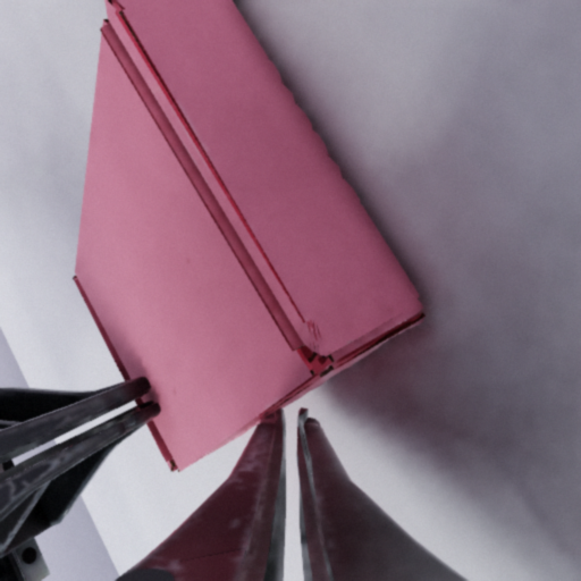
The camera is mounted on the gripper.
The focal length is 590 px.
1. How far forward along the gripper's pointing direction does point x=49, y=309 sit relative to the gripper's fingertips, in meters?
around 0.212m
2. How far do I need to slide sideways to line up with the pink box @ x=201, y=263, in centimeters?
left: 1.9cm
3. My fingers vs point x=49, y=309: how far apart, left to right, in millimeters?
left: 173mm
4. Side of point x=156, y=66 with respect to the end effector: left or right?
left
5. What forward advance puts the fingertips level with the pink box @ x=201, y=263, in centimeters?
around 1.1cm
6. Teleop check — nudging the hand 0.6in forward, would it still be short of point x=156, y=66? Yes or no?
yes
